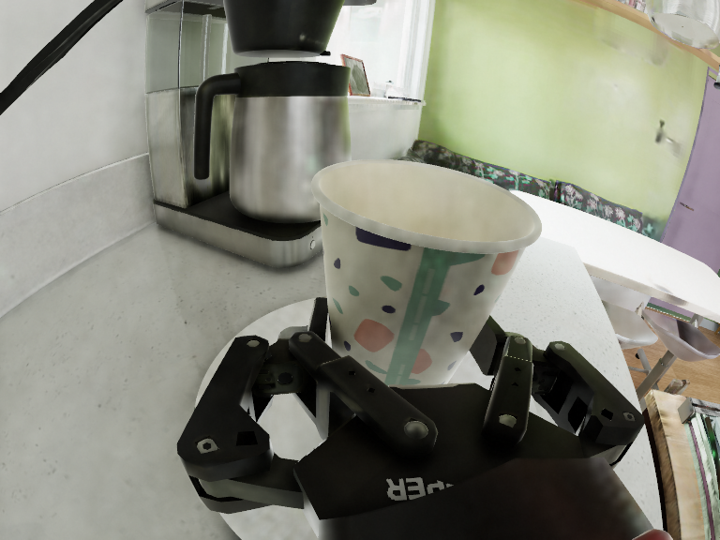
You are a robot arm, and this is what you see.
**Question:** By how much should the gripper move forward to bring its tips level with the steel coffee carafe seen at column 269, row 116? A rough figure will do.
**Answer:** Around 16 centimetres to go.

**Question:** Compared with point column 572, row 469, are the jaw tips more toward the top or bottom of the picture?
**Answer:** The jaw tips are closer to the top edge than point column 572, row 469.

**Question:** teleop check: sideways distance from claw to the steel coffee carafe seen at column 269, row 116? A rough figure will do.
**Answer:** 10 centimetres to the left or so.

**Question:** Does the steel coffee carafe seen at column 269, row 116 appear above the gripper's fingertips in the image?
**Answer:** Yes.

